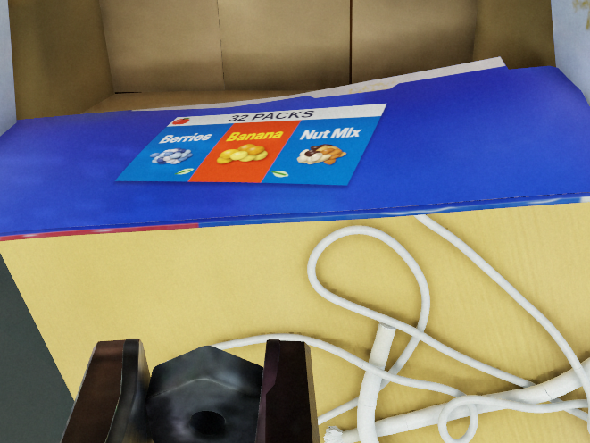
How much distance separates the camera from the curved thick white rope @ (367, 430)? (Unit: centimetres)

47.5 cm

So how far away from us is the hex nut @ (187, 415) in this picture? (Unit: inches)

3.5 in

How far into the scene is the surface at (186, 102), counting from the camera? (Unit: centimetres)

36.9 cm

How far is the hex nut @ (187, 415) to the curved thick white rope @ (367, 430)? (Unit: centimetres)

41.4 cm

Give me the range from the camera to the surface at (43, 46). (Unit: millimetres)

305 mm

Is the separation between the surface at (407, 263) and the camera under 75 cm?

yes

